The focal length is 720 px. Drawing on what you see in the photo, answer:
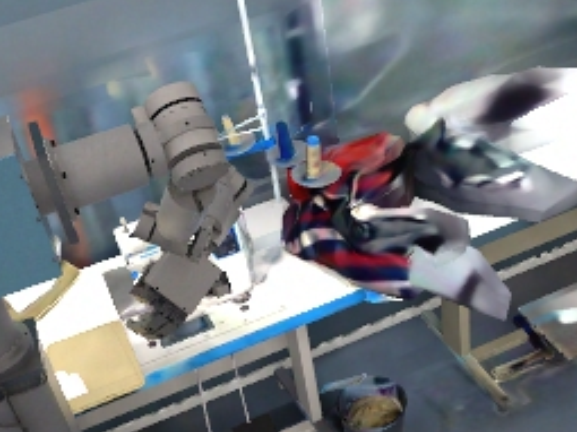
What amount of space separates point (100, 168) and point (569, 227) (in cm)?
190.1

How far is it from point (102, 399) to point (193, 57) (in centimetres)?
92.8

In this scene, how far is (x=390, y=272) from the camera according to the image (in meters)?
1.76

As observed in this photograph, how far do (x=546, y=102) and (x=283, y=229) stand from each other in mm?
833

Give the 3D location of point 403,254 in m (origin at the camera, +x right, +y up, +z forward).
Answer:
(0.269, -0.091, 1.741)

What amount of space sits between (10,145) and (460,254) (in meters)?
1.10

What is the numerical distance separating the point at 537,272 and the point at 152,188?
157.5 cm

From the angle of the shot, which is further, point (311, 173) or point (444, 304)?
point (444, 304)

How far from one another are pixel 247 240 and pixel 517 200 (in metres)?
0.70

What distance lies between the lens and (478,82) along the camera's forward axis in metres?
2.14

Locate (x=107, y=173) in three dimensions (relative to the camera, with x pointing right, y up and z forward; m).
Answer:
(-0.273, 0.065, 1.074)

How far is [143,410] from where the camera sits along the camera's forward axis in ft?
8.00

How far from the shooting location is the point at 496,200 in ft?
6.32

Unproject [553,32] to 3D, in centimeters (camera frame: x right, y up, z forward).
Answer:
(83.7, 58.4, 242.0)

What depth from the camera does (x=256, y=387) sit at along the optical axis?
2.54 meters

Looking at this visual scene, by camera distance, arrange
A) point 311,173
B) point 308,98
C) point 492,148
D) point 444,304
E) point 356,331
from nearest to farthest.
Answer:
point 311,173
point 492,148
point 308,98
point 444,304
point 356,331

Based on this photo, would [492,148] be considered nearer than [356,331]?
Yes

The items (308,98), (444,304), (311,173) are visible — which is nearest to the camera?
(311,173)

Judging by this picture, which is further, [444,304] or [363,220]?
[444,304]

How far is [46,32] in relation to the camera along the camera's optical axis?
1756mm

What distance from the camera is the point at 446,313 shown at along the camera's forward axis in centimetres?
245.3

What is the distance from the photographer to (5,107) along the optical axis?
1.79 m

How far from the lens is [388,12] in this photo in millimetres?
2135
